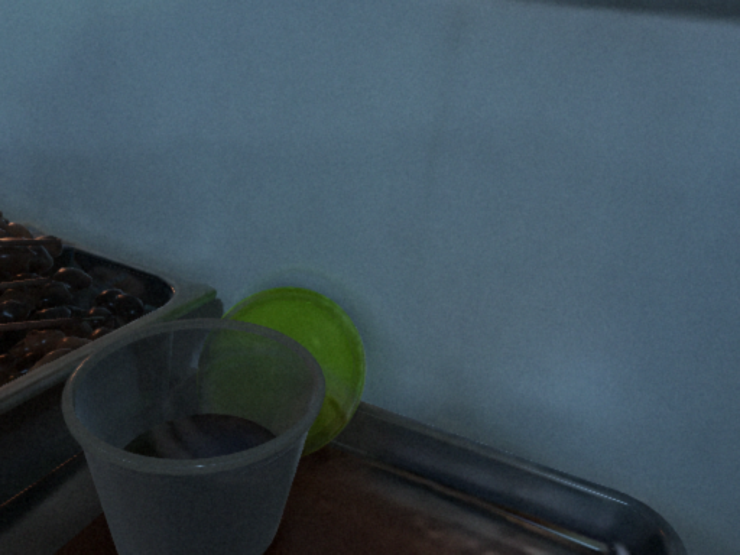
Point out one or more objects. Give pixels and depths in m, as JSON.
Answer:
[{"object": "skewered food", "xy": [35, 337], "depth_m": 0.313}, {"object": "clear plastic cup", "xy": [197, 483], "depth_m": 0.228}]

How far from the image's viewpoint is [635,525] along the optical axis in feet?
1.065

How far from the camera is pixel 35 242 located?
32.9 centimetres

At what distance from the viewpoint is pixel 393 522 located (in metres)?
0.332

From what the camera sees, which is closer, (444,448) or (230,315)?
(444,448)

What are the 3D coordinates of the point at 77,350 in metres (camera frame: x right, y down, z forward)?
(-0.174, 0.043, 0.297)

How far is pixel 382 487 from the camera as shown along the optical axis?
1.177ft

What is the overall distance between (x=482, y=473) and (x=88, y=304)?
14.05 inches

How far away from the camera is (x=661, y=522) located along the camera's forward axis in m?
0.315

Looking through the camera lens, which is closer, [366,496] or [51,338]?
[51,338]

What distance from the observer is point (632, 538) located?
0.324 m

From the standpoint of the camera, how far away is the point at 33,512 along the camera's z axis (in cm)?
27.5

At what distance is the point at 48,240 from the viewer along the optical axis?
13.09 inches

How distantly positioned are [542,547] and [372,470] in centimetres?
12.5

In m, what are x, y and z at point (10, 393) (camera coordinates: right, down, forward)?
(-0.183, 0.059, 0.255)

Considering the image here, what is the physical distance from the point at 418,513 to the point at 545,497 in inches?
3.47

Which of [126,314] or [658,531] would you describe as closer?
[658,531]

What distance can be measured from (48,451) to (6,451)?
30mm
